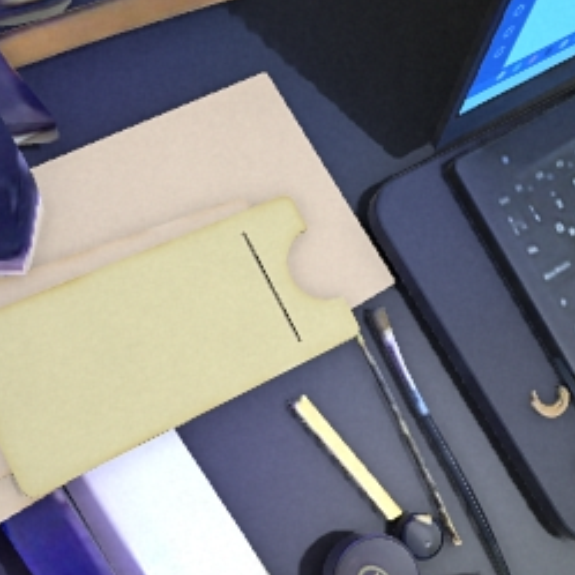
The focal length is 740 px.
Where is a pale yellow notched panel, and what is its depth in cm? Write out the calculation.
Location: (58, 347)
Opposite edges: (116, 261), (195, 417)
Size in pixels = sqrt((195 - 116)**2 + (417 - 261)**2) = 175 px
Real size ~ 9.7 cm
Distance from the camera = focal length * real size / size in pixels = 740 * 9.7 / 175 = 41.0 cm
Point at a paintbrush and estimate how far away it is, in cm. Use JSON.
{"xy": [416, 400], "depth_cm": 46.1}
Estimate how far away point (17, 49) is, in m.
0.413
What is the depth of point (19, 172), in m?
0.354
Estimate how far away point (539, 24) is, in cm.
40.8
